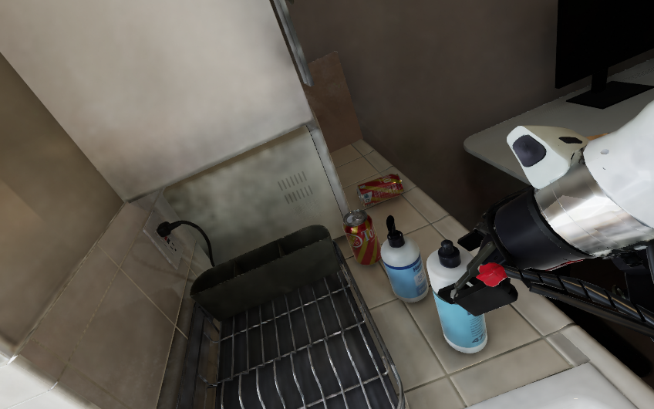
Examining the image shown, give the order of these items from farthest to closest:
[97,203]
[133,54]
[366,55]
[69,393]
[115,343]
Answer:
[366,55]
[97,203]
[133,54]
[115,343]
[69,393]

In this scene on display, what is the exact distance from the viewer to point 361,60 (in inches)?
43.45

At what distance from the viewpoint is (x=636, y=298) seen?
0.909ft

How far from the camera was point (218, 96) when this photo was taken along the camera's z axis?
464 mm

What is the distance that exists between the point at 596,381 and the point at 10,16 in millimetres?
915

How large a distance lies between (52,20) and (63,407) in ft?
1.59

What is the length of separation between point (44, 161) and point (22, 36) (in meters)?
0.18

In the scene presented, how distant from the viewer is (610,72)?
4.674ft

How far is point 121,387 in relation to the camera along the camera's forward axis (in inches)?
14.23

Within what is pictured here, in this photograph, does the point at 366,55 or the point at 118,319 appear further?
the point at 366,55

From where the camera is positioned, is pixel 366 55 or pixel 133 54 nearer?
pixel 133 54

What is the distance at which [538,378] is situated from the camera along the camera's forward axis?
0.46m

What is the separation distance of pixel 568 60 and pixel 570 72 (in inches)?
1.88

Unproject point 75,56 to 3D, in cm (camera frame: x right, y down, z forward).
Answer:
(-37.6, -21.9, 38.2)

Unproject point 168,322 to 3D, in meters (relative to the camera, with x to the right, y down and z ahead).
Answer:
(-0.286, 0.203, 0.500)

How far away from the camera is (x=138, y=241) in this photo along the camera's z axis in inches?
19.63

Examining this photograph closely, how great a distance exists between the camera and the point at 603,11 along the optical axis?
1.12m
